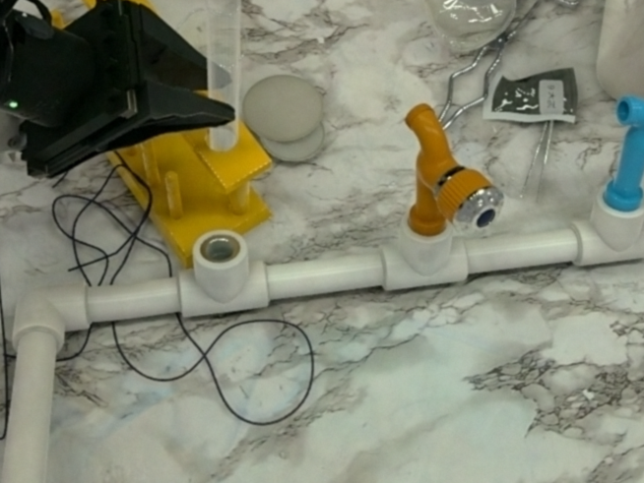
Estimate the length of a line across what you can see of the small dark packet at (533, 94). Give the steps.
Actual span ≈ 7.4 cm
Opposite edges: (488, 93), (577, 95)
Span in pixels = √((577 - 488)² + (95 - 93)²) = 89 px
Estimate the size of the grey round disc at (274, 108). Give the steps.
Actual span ≈ 6.6 cm
Opposite edges: (242, 108), (323, 108)
Span in pixels = 323 - 242 = 81 px
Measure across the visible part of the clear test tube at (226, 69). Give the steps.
Actual span ≈ 1.9 cm
Opposite edges: (207, 69), (239, 69)
Span in pixels = 239 - 207 = 32 px
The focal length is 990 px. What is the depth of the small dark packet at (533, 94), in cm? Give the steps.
Distance from the camera = focal length × actual span / span in pixels = 990 × 7.4 / 89 = 82.3 cm
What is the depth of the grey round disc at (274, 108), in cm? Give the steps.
Distance from the camera = focal length × actual span / span in pixels = 990 × 6.6 / 81 = 80.7 cm
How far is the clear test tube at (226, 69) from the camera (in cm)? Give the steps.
Distance from the camera = focal length × actual span / span in pixels = 990 × 1.9 / 32 = 58.8 cm
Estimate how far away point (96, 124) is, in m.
0.57
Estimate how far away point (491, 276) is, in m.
0.76
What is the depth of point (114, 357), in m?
0.71
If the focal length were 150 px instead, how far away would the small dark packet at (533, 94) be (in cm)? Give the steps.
Distance from the camera = focal length × actual span / span in pixels = 150 × 7.4 / 89 = 12.5 cm
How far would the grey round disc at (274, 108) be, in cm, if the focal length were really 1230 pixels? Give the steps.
Distance from the camera = focal length × actual span / span in pixels = 1230 × 6.6 / 81 = 100.2 cm
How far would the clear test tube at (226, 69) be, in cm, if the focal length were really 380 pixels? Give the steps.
Distance from the camera = focal length × actual span / span in pixels = 380 × 1.9 / 32 = 22.6 cm
